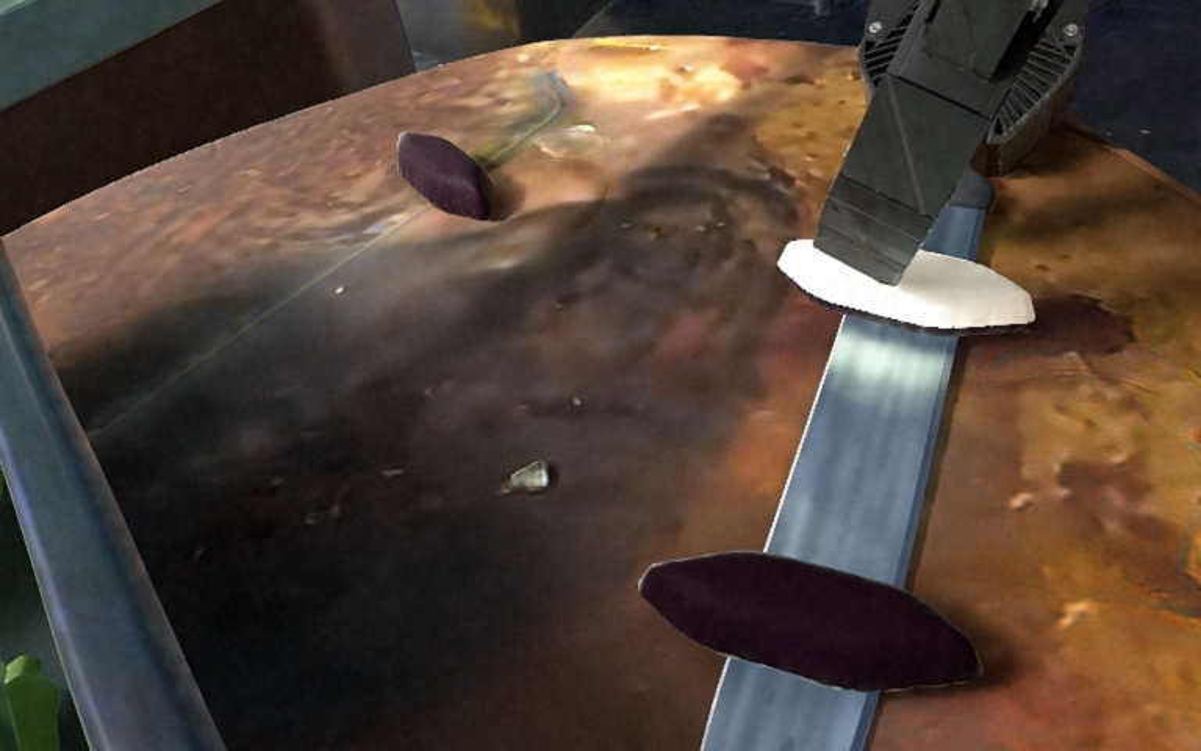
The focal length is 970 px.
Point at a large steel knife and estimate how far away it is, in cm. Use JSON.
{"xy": [885, 421], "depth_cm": 26.6}
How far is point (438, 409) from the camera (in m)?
0.31
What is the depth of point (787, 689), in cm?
21.4
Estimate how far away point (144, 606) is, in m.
0.15
